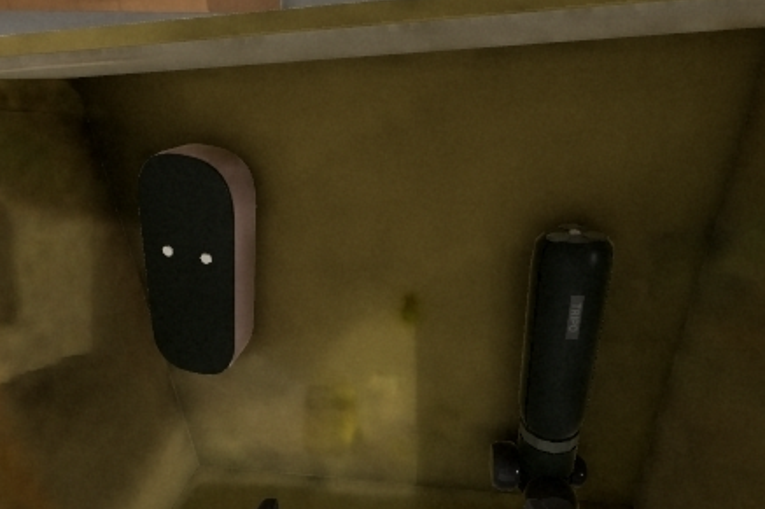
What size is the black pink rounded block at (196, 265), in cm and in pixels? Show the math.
Real span ≈ 11.2 cm
Opposite edges: (196, 143), (196, 372)
Span in pixels = 372 − 143 = 229 px
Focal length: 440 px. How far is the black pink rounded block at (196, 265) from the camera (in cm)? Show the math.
Distance = focal length × real span ÷ span in pixels = 440 × 11.2 ÷ 229 = 21.5 cm
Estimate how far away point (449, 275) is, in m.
0.210
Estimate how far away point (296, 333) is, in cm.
23.9
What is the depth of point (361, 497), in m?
0.270
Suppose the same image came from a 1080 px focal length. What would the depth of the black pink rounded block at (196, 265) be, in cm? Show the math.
Distance = focal length × real span ÷ span in pixels = 1080 × 11.2 ÷ 229 = 52.8 cm
